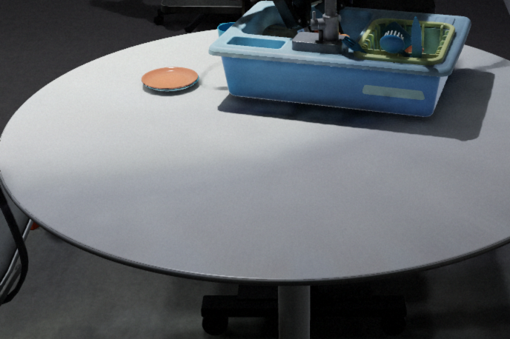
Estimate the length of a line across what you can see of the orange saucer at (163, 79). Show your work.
True size: about 9.7 cm
Opposite edges: (141, 80), (197, 75)
Apparent size = sqrt((197 - 141)^2 + (80 - 75)^2) = 56 px
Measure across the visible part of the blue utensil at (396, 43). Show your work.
True size: about 3.3 cm
Opposite edges: (394, 53), (399, 32)
Apparent size = sqrt((399 - 394)^2 + (53 - 32)^2) = 22 px
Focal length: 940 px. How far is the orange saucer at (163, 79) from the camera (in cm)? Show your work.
Depth = focal length * true size / apparent size = 940 * 9.7 / 56 = 162.8 cm
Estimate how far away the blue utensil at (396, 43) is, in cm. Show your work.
Depth = focal length * true size / apparent size = 940 * 3.3 / 22 = 141.0 cm
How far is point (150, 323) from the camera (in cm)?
274.4
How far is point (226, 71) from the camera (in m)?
1.548
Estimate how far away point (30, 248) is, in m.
3.131
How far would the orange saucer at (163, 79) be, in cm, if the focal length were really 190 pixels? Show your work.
Depth = focal length * true size / apparent size = 190 * 9.7 / 56 = 32.9 cm
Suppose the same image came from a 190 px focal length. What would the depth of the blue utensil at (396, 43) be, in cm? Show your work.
Depth = focal length * true size / apparent size = 190 * 3.3 / 22 = 28.5 cm
